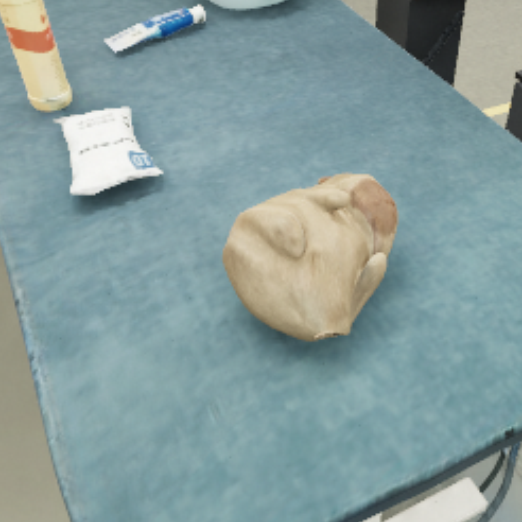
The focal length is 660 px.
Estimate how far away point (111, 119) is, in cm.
92.9
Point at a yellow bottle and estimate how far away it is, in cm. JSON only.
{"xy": [58, 94], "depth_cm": 100.0}
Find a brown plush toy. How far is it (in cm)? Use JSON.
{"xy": [283, 240], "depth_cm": 61.8}
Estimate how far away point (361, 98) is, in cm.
105.7
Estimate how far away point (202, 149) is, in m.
0.947
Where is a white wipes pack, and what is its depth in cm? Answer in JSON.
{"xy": [119, 153], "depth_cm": 86.9}
